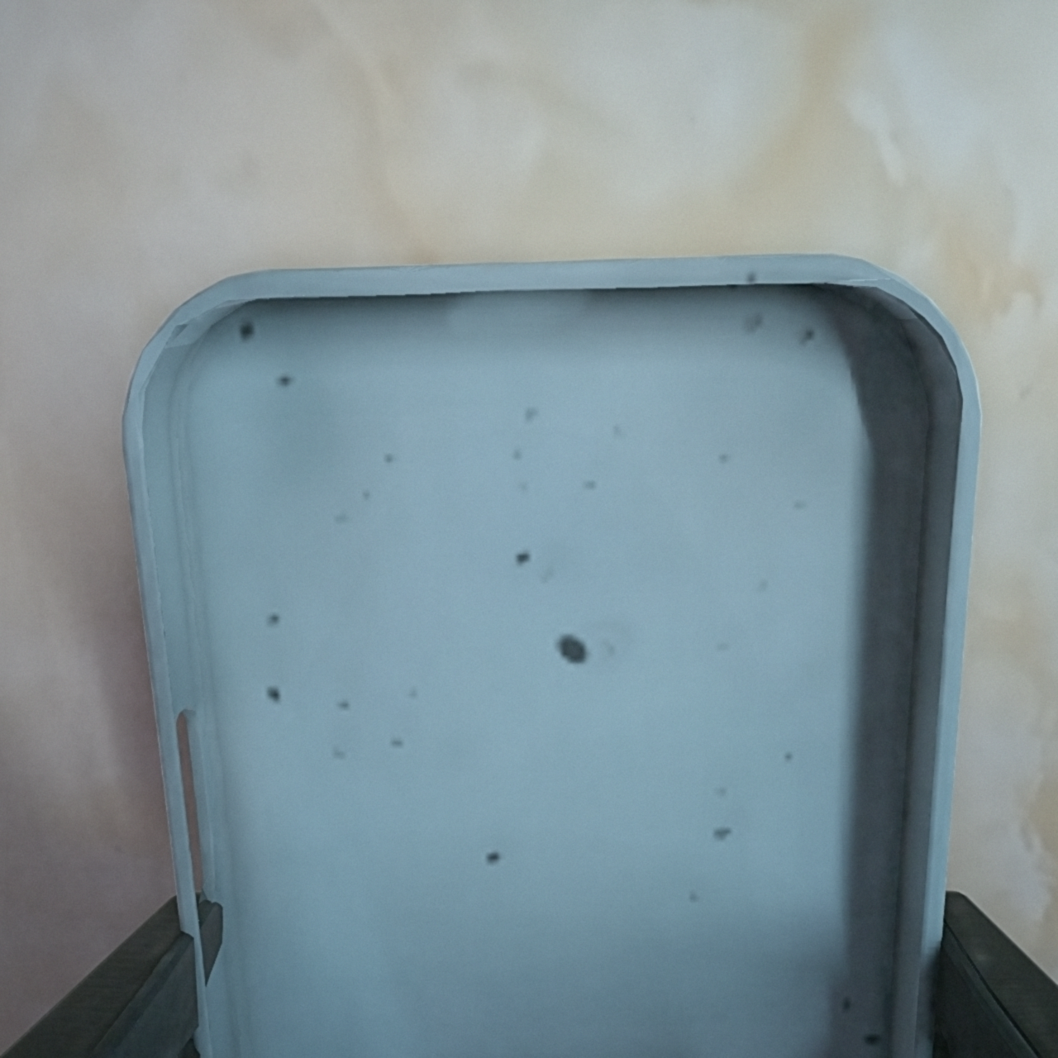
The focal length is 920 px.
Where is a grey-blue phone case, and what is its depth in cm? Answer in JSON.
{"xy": [591, 795], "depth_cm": 9.5}
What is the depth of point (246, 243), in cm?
12.9
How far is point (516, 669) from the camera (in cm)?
9.3
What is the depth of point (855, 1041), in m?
0.100
